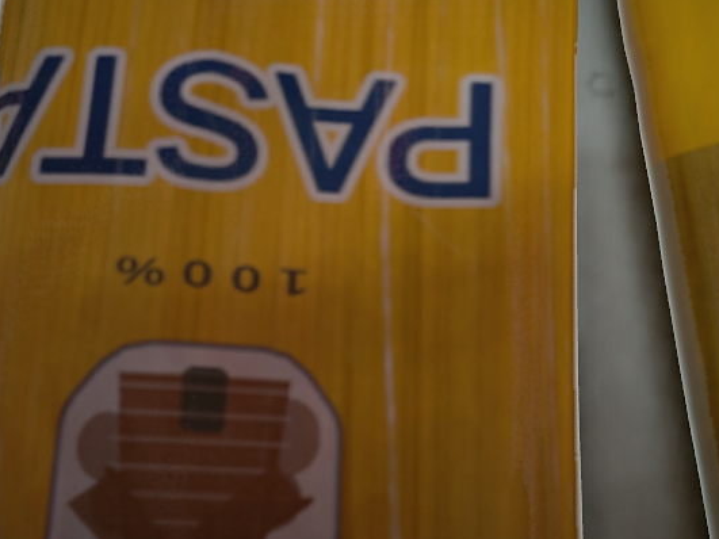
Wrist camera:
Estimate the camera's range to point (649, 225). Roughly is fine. approx. 14 centimetres
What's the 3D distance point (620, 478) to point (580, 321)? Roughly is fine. approx. 2 centimetres
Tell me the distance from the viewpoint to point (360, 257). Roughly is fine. approx. 11 centimetres
